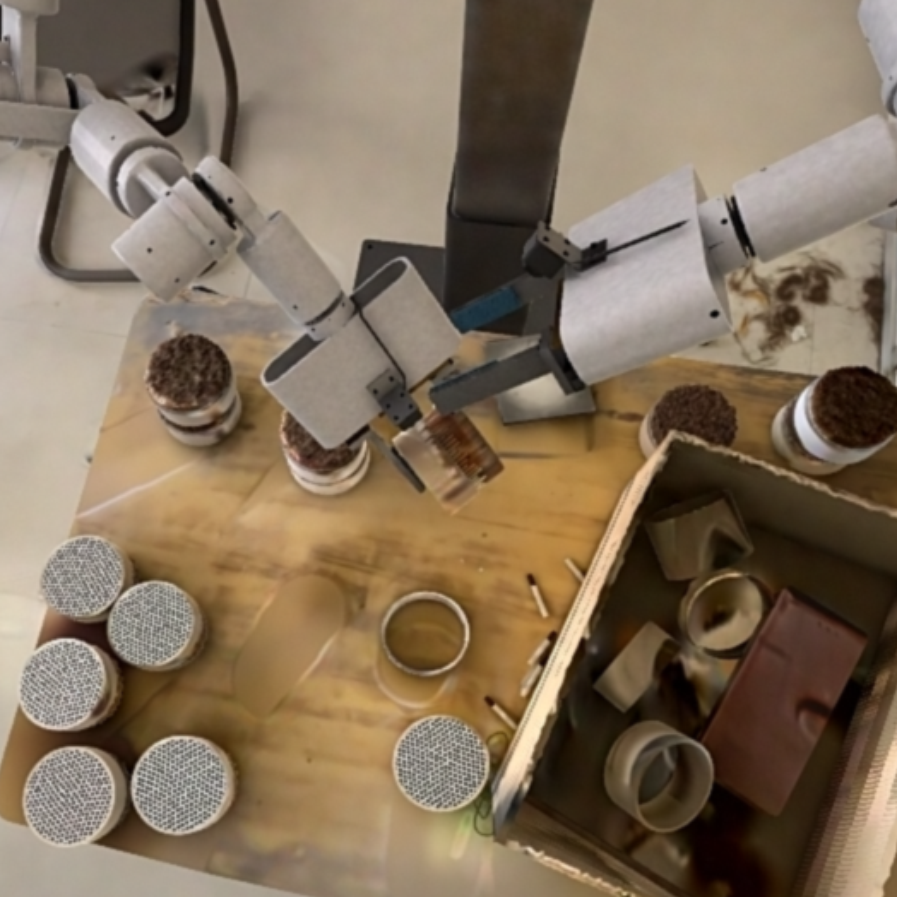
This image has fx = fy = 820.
What's the physical length of the reddish-brown rectangular case?
Somewhere around 202 mm.
The reddish-brown rectangular case — depth?
I'd estimate 788 mm.
What is the true 3D distance from the reddish-brown rectangular case @ <793, 668> to the short mesh-topped cylinder @ <173, 625>?
Around 628 mm.
The short mesh-topped cylinder @ <173, 625> less wide than 200 mm?
yes
